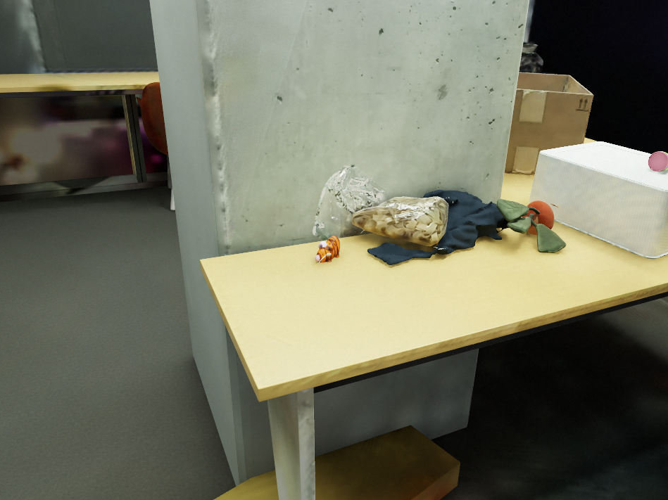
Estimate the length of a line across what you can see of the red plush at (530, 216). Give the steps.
Real size ≈ 16.4 cm
Endpoints: (509, 200), (565, 245)
Size in pixels = √((565 - 509)² + (245 - 200)²) = 72 px
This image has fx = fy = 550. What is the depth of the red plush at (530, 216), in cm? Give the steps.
Depth = focal length × real size / size in pixels = 550 × 16.4 / 72 = 125.3 cm
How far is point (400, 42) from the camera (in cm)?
115.6
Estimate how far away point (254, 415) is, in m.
1.380
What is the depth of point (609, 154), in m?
1.445
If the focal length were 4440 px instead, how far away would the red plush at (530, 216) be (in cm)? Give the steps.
Depth = focal length × real size / size in pixels = 4440 × 16.4 / 72 = 1011.3 cm
